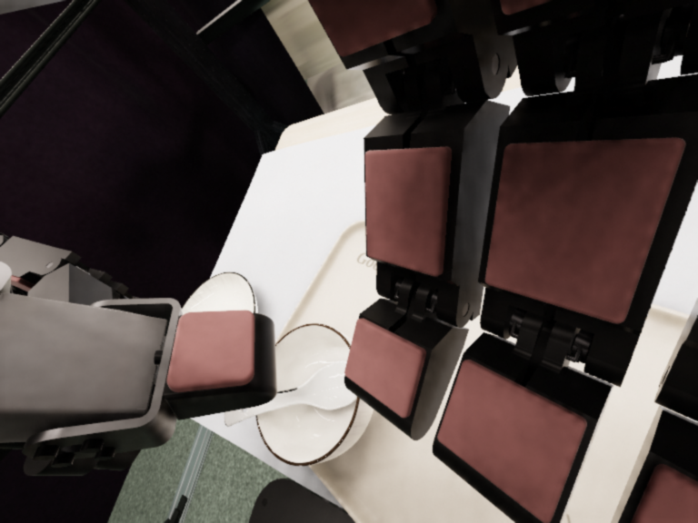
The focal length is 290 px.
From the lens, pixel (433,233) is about 6.7 cm away.
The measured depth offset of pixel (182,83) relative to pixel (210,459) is 34.0 cm.
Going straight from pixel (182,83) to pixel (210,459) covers 174.5 cm.
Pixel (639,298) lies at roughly 4.8 cm from the camera.
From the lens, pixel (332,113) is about 60.6 cm away.
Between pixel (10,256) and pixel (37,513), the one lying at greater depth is pixel (37,513).
